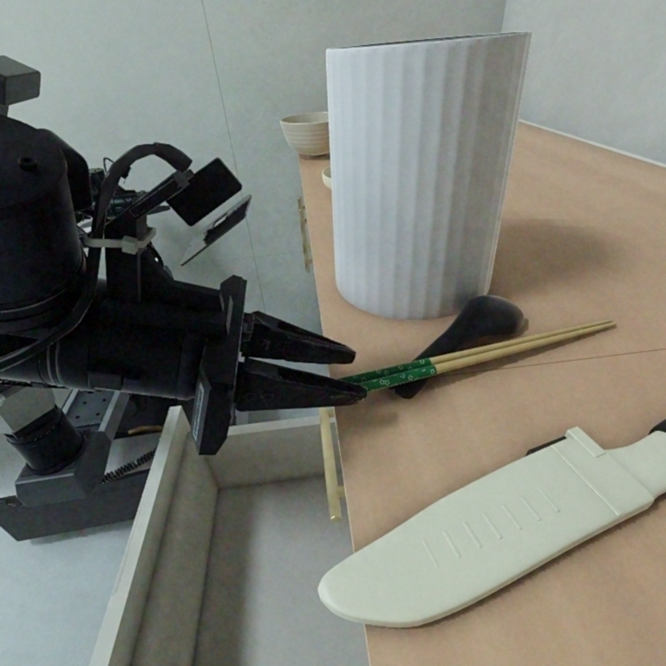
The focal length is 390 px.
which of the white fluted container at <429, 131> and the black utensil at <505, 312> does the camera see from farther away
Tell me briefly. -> The black utensil is further away.
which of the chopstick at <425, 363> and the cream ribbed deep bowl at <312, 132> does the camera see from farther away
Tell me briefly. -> The cream ribbed deep bowl is further away.
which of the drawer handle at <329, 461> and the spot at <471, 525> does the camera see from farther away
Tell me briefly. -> The drawer handle at <329, 461> is further away.
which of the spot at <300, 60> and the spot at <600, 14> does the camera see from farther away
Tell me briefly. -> The spot at <300, 60> is further away.
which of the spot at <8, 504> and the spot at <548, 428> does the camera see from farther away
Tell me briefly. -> The spot at <8, 504> is further away.
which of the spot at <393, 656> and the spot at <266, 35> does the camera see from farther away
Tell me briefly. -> The spot at <266, 35> is further away.
